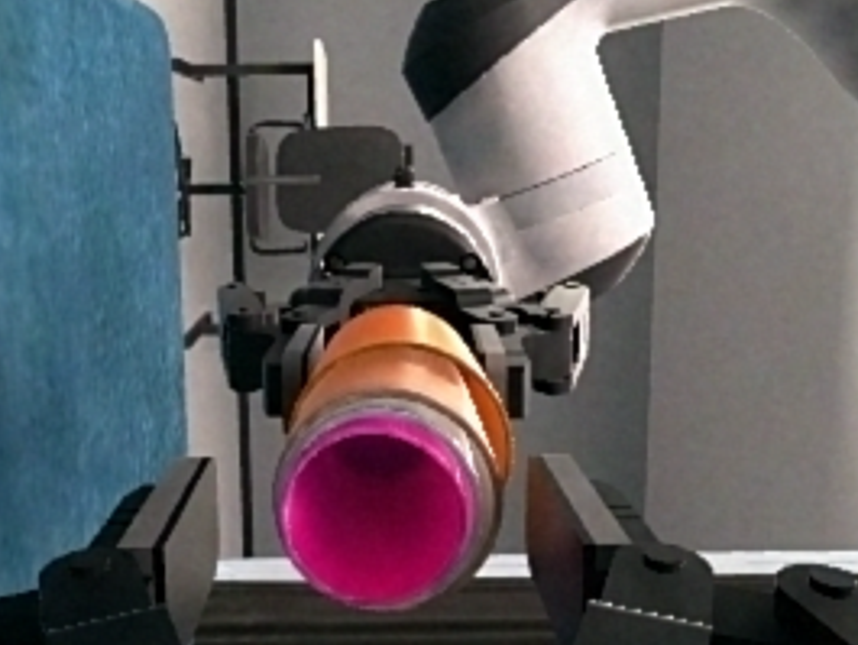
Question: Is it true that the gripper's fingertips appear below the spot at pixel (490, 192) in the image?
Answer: yes

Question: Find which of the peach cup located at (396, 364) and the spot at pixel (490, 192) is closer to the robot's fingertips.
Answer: the peach cup located at (396, 364)

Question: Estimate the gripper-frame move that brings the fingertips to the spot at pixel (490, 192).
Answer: right by 6.5 cm, up by 4.2 cm, forward by 29.0 cm

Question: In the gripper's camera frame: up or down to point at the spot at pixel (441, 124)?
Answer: up

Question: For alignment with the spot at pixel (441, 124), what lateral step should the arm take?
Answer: right by 4.0 cm

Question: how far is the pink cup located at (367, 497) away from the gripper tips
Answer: 3.1 cm

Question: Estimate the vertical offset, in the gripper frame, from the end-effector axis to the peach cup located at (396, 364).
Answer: up by 2.3 cm

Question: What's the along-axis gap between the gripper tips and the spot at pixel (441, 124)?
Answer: 30.6 cm

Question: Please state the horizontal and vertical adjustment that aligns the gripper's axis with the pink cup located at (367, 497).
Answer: left by 0.1 cm, down by 1.0 cm

